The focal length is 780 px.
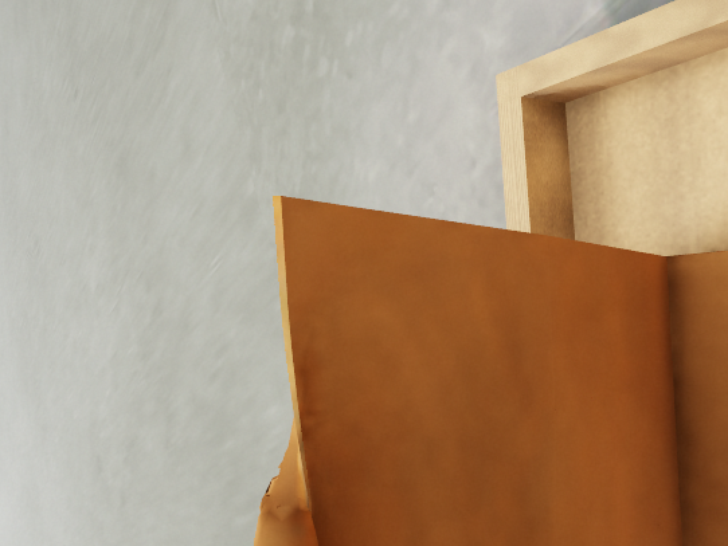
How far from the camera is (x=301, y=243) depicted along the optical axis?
92mm

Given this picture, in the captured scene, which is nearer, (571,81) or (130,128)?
(571,81)

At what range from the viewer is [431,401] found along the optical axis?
10.9 cm

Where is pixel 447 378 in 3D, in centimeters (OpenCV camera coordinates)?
(1.2, 1.5, 11.2)

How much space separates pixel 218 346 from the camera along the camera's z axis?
0.41 m

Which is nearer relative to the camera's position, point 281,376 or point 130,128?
point 281,376

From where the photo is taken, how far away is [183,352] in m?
0.45

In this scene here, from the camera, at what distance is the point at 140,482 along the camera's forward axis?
0.52 metres

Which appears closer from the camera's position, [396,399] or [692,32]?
[396,399]

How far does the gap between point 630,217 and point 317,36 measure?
6.88 inches

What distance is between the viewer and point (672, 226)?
0.621 ft

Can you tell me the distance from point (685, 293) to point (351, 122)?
163 millimetres

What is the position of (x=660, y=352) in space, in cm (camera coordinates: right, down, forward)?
(6.5, 1.8, 17.4)

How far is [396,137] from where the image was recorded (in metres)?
0.28

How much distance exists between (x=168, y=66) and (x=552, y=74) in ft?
1.03

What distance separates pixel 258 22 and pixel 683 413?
268 millimetres

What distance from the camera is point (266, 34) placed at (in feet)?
1.18
